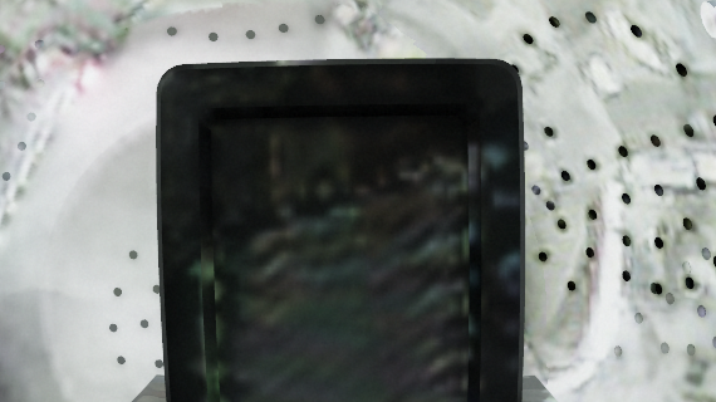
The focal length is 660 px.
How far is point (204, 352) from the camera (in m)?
0.09
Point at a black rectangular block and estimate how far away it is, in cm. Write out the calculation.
Location: (294, 270)
Opposite edges: (163, 357), (523, 357)
Size in pixels = 523 − 163 = 360 px
Actual size ≈ 5.2 cm
Distance from the camera = focal length × actual size / size in pixels = 660 × 5.2 / 360 = 9.5 cm
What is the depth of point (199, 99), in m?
0.09
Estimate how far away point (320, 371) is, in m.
0.09
